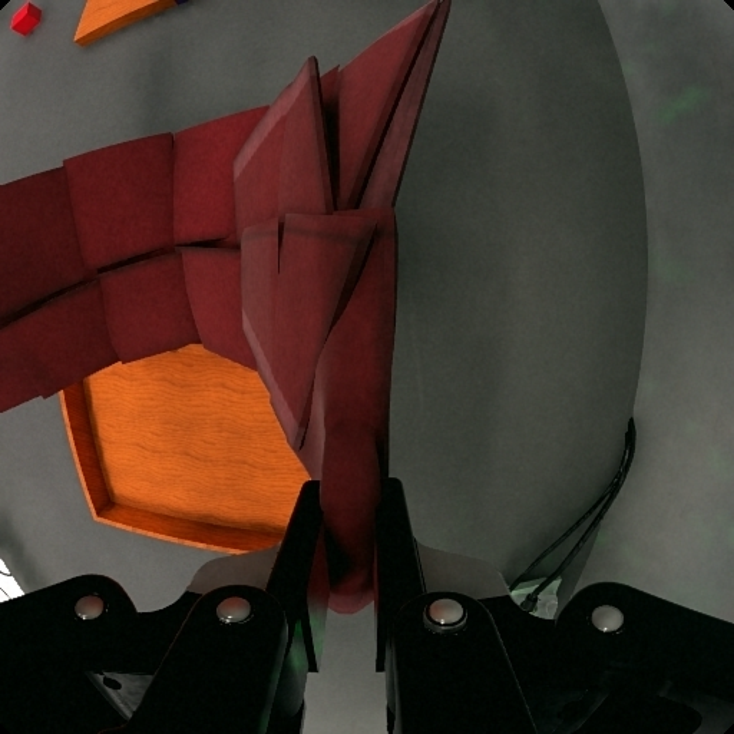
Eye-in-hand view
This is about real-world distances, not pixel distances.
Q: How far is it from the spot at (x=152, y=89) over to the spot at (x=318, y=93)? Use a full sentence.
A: Measured point to point, the spot at (x=152, y=89) and the spot at (x=318, y=93) are 307mm apart.
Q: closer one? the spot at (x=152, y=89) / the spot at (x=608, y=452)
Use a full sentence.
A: Between the spot at (x=152, y=89) and the spot at (x=608, y=452), the one closer to the camera is the spot at (x=152, y=89).
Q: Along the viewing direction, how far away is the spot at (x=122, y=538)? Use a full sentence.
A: The range from the camera to the spot at (x=122, y=538) is 368mm.
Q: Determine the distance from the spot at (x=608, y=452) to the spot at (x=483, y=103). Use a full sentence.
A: The estimated distance from the spot at (x=483, y=103) to the spot at (x=608, y=452) is 403mm.
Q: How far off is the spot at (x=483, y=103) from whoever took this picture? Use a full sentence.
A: The distance from the camera to the spot at (x=483, y=103) is 251mm.
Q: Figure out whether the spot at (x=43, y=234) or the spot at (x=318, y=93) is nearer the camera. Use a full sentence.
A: Looking at the spot at (x=318, y=93) and the spot at (x=43, y=234), the camera sits closer to the spot at (x=318, y=93).
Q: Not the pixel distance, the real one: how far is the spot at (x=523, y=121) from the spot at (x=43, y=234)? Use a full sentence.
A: Between the spot at (x=523, y=121) and the spot at (x=43, y=234), the distance is 402mm.
